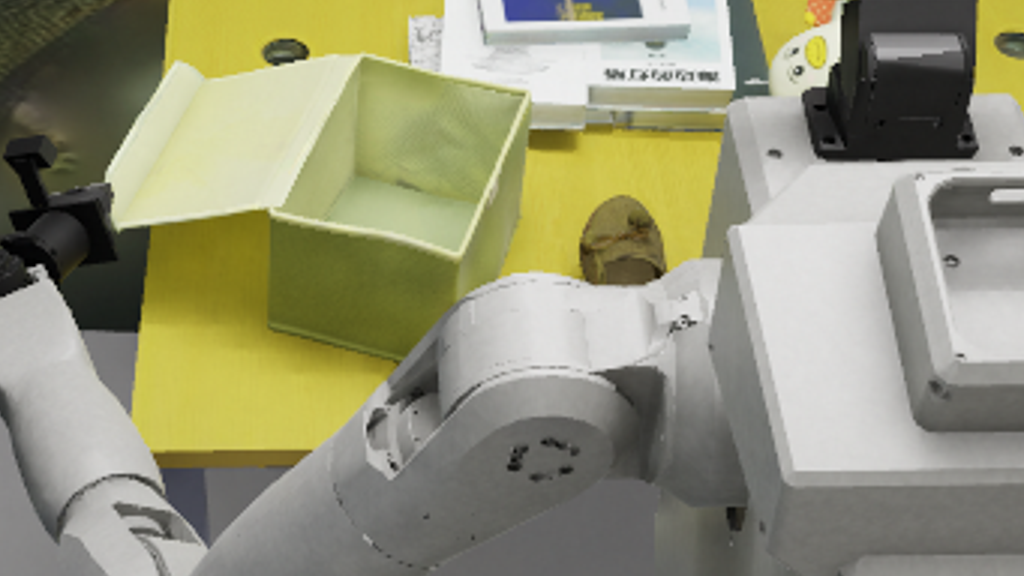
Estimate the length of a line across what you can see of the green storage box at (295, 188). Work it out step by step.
Real size ~ 41.5 cm
Edges: (117, 150), (512, 236)
Size in the image = sqrt((512 - 117)**2 + (236 - 150)**2) = 404 px
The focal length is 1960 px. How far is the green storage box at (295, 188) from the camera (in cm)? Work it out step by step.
Distance from the camera = focal length * real size / size in the image = 1960 * 41.5 / 404 = 201.3 cm
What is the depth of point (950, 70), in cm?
113.6
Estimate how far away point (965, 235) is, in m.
0.999
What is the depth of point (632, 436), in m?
1.190
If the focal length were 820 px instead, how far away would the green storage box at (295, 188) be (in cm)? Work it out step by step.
Distance from the camera = focal length * real size / size in the image = 820 * 41.5 / 404 = 84.2 cm
